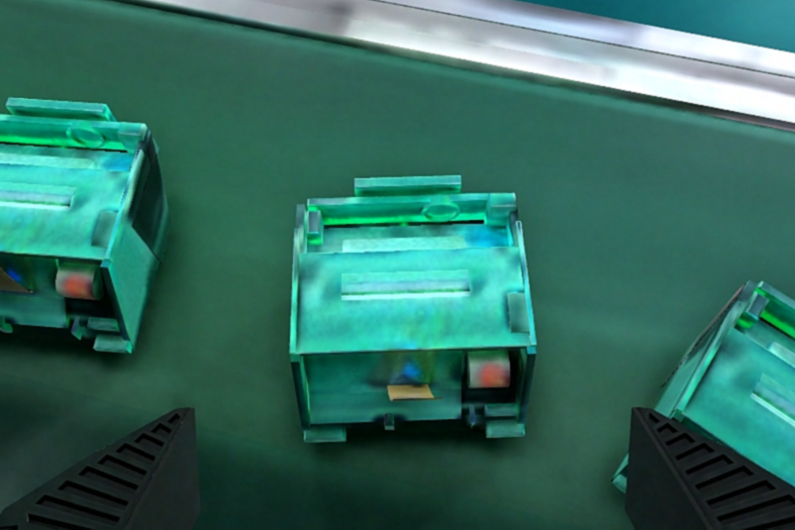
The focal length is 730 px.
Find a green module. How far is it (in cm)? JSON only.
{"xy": [390, 294], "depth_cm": 22.2}
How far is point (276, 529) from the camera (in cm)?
23.3
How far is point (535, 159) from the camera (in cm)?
29.8
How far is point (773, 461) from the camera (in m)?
0.199
